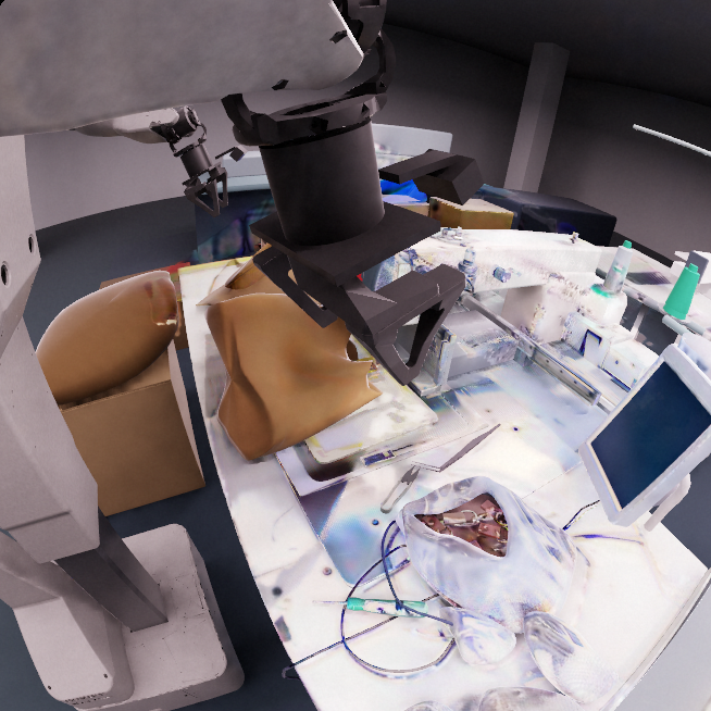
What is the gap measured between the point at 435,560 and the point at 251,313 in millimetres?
422

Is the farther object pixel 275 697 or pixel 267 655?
pixel 267 655

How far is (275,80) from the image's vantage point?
5.13 inches

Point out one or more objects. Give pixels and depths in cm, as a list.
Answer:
- monitor (640, 458): 38.0 cm
- brown wavy sheet (290, 381): 59.2 cm

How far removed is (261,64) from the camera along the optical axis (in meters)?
0.115

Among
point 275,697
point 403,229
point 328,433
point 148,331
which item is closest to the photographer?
point 403,229

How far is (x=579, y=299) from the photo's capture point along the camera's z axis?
2.821ft

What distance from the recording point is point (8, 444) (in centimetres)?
41.4

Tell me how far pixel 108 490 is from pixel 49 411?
0.935m

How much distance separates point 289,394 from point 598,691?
1.806ft

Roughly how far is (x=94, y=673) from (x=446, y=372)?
104.5 centimetres

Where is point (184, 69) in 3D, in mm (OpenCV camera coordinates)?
(-57, -88, 96)

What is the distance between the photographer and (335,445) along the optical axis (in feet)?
1.964

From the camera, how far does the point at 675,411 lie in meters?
0.353

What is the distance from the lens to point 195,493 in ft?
4.840

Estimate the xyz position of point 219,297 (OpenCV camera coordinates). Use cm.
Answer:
(-34.0, -14.6, 95.4)

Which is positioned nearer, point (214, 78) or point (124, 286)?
point (214, 78)

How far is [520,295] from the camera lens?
87.0 cm
